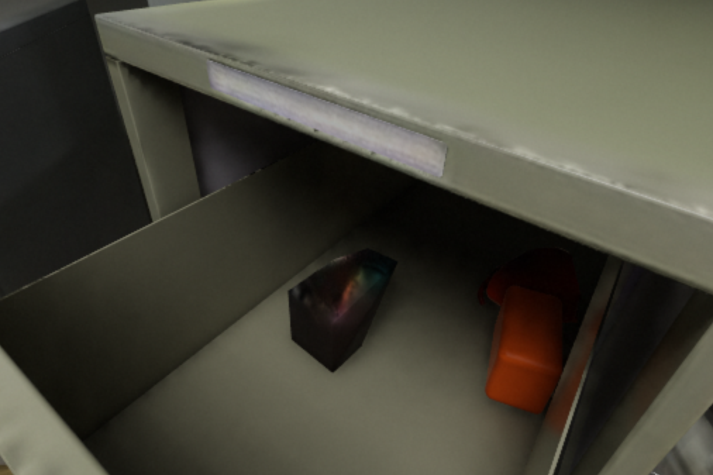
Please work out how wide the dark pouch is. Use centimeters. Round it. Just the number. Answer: 8
